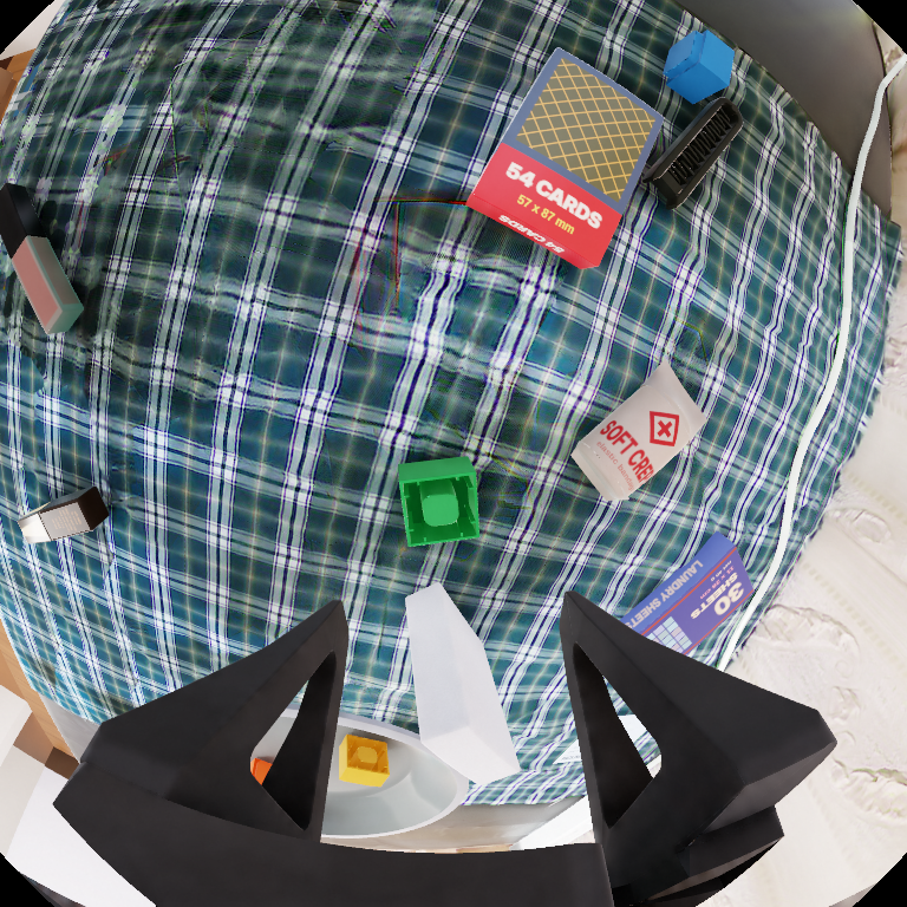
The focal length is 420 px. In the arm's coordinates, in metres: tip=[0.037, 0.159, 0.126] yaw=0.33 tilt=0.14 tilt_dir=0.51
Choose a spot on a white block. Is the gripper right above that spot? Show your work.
White block: at (469, 703)
Where the gripper would land: (430, 510)
Error right in the picture ≈ 0.008 m
Error up in the picture ≈ -0.060 m
Picture right, in the arm's axes = (cos(yaw), sin(yaw)) = (cos(0.33), sin(0.33)) = (0.946, 0.324)
Picture up, in the arm's axes = (-sin(yaw), cos(yaw)) = (-0.324, 0.946)
Move = error right × picture right + error up × picture up = 0.008 × (0.946, 0.324) + (-0.060) × (-0.324, 0.946) = (0.027, -0.054) m
Target = tip + move = (0.037, 0.159) + (0.027, -0.054) = (0.064, 0.105) m
Length of the move = √(0.027² + (-0.054)²) = 0.060 m
Lined up (within 0.02 m)? 0.060 ≥ 0.02, so no
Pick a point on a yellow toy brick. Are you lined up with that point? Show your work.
Yellow toy brick: at (360, 765)
Where the gripper would land: (430, 510)
Error right in the picture ≈ -0.059 m
Error up in the picture ≈ -0.201 m
Picture right, in the arm's axes = (cos(yaw), sin(yaw)) = (cos(0.33), sin(0.33)) = (0.946, 0.324)
Picture up, in the arm's axes = (-sin(yaw), cos(yaw)) = (-0.324, 0.946)
Move = error right × picture right + error up × picture up = -0.059 × (0.946, 0.324) + (-0.201) × (-0.324, 0.946) = (0.009, -0.209) m
Target = tip + move = (0.037, 0.159) + (0.009, -0.209) = (0.046, -0.050) m
Length of the move = √(0.009² + (-0.209)²) = 0.209 m
Lined up (within 0.02 m)? 0.209 ≥ 0.02, so no
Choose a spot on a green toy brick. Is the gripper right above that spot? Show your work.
Green toy brick: at (451, 494)
Where the gripper would land: (430, 510)
Error right in the picture ≈ 0.010 m
Error up in the picture ≈ 0.006 m
Picture right, in the arm's axes = (cos(yaw), sin(yaw)) = (cos(0.33), sin(0.33)) = (0.946, 0.324)
Picture up, in the arm's axes = (-sin(yaw), cos(yaw)) = (-0.324, 0.946)
Move = error right × picture right + error up × picture up = 0.010 × (0.946, 0.324) + 0.006 × (-0.324, 0.946) = (0.008, 0.009) m
Target = tip + move = (0.037, 0.159) + (0.008, 0.009) = (0.045, 0.168) m
Length of the move = √(0.008² + 0.009²) = 0.012 m
Lined up (within 0.02 m)? 0.012 < 0.02, so yes
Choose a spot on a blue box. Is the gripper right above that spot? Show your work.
Blue box: at (670, 609)
Where the gripper would land: (430, 510)
Error right in the picture ≈ 0.145 m
Error up in the picture ≈ -0.089 m
Picture right, in the arm's axes = (cos(yaw), sin(yaw)) = (cos(0.33), sin(0.33)) = (0.946, 0.324)
Picture up, in the arm's axes = (-sin(yaw), cos(yaw)) = (-0.324, 0.946)
Move = error right × picture right + error up × picture up = 0.145 × (0.946, 0.324) + (-0.089) × (-0.324, 0.946) = (0.166, -0.037) m
Target = tip + move = (0.037, 0.159) + (0.166, -0.037) = (0.203, 0.122) m
Length of the move = √(0.166² + (-0.037)²) = 0.170 m
Lined up (within 0.02 m)? 0.170 ≥ 0.02, so no
